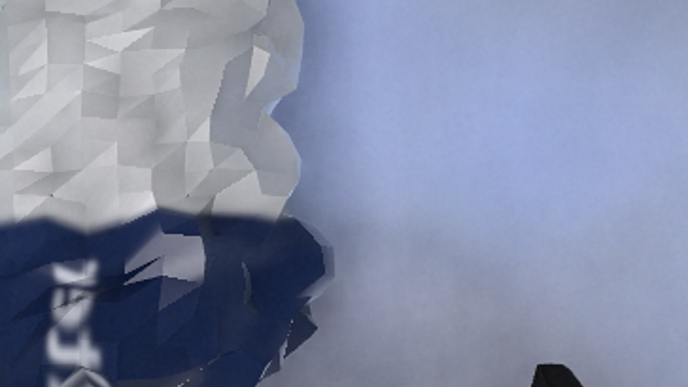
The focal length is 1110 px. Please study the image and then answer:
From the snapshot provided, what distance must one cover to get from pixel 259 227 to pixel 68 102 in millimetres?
30

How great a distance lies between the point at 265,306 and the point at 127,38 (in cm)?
3.9

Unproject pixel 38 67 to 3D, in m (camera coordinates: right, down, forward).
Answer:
(-0.037, -0.015, 0.130)

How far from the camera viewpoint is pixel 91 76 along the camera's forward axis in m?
0.133

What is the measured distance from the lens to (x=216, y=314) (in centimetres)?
13.7

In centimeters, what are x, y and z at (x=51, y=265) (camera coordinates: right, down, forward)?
(-3.5, 0.9, 13.2)

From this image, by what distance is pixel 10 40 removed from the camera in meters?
0.129

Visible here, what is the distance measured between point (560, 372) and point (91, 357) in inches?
2.05

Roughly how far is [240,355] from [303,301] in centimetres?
1.3

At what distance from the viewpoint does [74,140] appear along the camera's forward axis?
5.14 inches

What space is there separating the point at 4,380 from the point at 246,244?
3.4cm

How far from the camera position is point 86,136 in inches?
5.12

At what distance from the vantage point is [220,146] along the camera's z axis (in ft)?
0.451

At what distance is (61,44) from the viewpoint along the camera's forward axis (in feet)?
0.434

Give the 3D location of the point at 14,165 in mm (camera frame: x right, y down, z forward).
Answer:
(-40, -3, 133)

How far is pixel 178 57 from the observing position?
13.4 cm

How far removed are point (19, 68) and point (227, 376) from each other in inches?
1.84

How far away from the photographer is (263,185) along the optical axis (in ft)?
0.467
